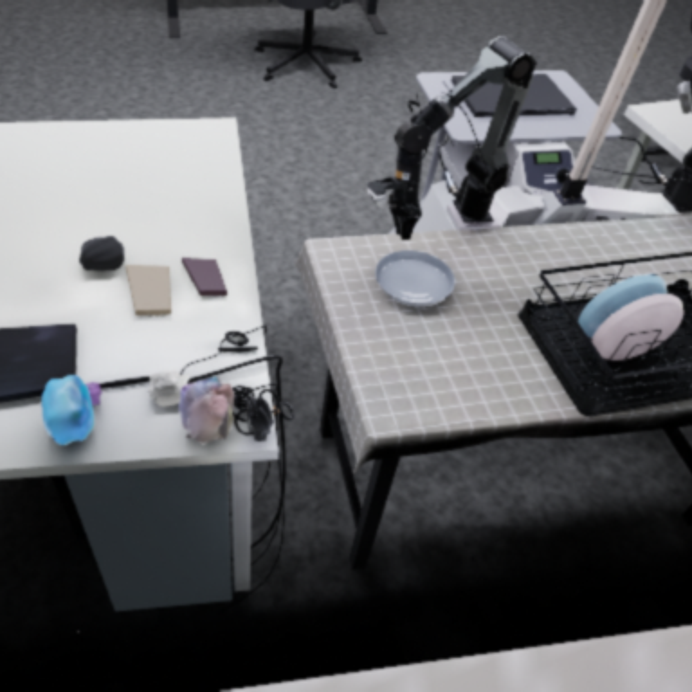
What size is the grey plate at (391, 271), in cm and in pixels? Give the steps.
Physical size ≈ 17.9 cm
Edge pixels: (377, 278), (453, 278)
Size in the image = 453 − 377 = 76 px
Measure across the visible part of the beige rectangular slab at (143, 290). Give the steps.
Physical size ≈ 9.1 cm
Edge pixels: (129, 290), (171, 290)
Size in the image = 171 − 129 = 42 px
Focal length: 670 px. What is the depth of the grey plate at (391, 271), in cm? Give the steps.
Depth = focal length × physical size ÷ size in the image = 670 × 17.9 ÷ 76 = 157.8 cm
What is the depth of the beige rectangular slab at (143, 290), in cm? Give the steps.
Depth = focal length × physical size ÷ size in the image = 670 × 9.1 ÷ 42 = 145.2 cm
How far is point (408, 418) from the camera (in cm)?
129.2
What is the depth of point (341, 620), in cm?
175.3
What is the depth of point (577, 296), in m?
1.496
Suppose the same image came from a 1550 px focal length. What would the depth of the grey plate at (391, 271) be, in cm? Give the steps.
Depth = focal length × physical size ÷ size in the image = 1550 × 17.9 ÷ 76 = 365.1 cm
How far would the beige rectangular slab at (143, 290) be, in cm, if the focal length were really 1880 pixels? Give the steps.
Depth = focal length × physical size ÷ size in the image = 1880 × 9.1 ÷ 42 = 407.3 cm
